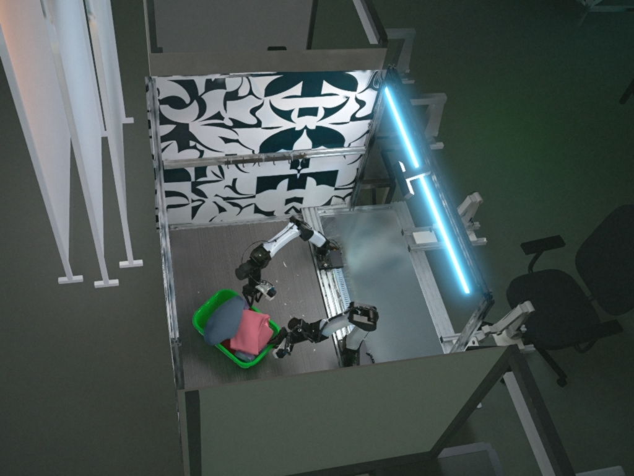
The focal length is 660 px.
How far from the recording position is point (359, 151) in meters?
3.285

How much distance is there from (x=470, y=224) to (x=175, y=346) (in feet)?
6.463

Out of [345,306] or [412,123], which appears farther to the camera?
[345,306]

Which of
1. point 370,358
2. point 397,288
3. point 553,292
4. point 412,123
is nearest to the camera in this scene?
point 412,123

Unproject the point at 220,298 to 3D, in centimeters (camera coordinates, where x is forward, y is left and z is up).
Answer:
(311.8, 45.5, -28.5)

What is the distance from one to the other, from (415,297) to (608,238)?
1169 mm

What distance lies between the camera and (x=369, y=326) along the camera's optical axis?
2.735 m

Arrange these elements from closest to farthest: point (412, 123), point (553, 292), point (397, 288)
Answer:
point (412, 123)
point (397, 288)
point (553, 292)

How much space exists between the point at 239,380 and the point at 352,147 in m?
1.251

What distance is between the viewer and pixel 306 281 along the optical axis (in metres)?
3.318

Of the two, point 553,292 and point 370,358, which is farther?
point 553,292

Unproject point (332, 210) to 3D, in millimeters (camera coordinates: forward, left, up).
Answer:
(3626, -87, 151)

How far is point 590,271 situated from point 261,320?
1.969m

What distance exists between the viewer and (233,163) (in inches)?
124.18

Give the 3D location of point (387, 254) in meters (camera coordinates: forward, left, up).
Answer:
(3.486, -0.372, -0.087)

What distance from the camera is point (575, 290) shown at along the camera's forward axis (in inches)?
152.01

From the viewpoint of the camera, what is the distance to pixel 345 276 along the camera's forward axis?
3.364 meters

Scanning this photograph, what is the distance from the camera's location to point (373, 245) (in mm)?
3512

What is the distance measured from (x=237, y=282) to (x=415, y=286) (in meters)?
0.909

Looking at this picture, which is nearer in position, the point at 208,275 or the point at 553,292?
the point at 208,275

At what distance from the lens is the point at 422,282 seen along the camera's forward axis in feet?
11.183

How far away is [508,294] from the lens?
3.808 m

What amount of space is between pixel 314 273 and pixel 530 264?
1.413 meters
